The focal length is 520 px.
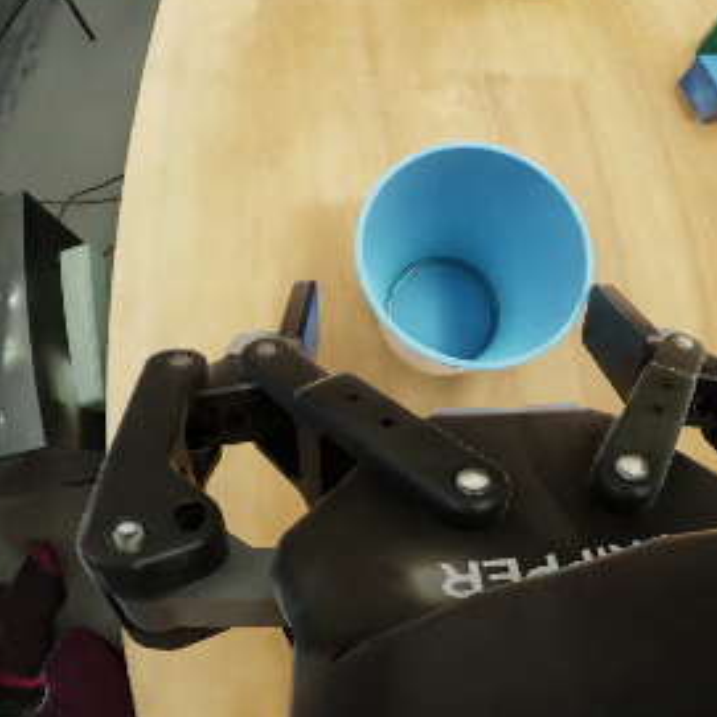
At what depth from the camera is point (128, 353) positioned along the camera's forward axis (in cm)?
23.7

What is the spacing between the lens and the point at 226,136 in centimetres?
25.7

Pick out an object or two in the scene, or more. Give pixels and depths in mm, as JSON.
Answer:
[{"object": "blue cup", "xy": [488, 268], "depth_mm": 230}, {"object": "blue cube", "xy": [710, 91], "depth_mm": 238}]

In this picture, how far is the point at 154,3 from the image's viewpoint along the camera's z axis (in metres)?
1.169

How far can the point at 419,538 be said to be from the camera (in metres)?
0.073

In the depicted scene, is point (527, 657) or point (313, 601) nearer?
point (527, 657)

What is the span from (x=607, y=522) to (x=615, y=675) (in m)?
0.046

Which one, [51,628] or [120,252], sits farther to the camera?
[51,628]

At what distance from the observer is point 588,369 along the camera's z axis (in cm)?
23.4

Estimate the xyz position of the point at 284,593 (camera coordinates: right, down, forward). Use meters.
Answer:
(-0.010, 0.033, 0.068)

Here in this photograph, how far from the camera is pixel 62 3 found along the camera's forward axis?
118.4 centimetres

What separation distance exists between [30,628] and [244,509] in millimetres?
928

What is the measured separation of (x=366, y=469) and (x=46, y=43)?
66.58 inches

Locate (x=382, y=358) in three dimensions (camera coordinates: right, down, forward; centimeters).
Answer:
(1.1, 0.0, 23.6)

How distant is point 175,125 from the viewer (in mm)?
259

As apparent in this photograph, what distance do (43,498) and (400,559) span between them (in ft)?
3.731

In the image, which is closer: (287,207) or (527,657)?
(527,657)

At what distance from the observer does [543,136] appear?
0.256 m
